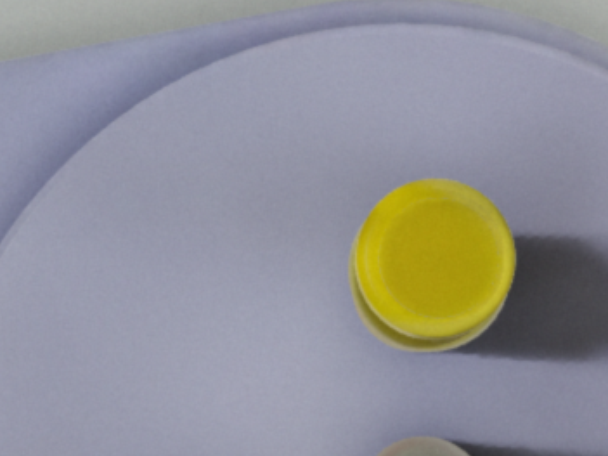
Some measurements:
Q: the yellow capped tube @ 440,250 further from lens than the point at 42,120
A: Nope
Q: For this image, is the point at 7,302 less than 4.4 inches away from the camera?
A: Nope
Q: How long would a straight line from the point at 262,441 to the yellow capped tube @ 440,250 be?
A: 3.0 inches
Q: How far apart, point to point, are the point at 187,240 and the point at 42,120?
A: 1.4 inches
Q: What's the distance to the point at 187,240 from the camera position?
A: 8.2 inches
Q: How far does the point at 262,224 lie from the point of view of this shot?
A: 8.1 inches
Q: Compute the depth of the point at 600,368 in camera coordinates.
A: 8.0 inches
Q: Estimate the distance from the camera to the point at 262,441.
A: 8.0 inches
